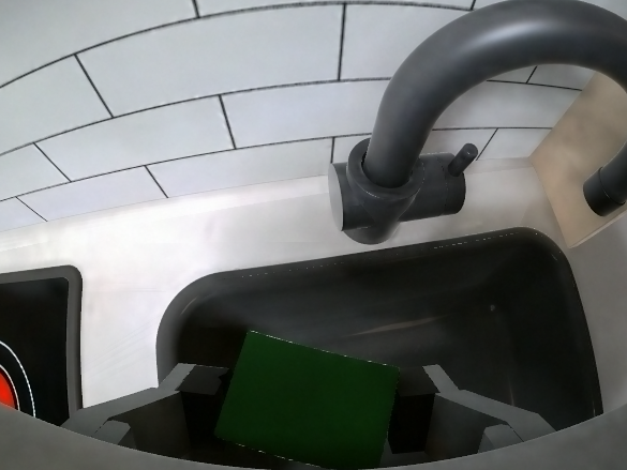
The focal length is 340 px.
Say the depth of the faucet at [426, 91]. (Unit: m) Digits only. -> 0.086
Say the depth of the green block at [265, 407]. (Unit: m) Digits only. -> 0.066
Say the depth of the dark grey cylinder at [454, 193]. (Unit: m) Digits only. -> 0.147
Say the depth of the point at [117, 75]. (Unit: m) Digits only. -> 0.102
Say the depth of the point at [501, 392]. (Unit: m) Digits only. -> 0.197
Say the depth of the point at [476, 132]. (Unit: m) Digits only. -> 0.170
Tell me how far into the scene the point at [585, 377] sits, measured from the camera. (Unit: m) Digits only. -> 0.141
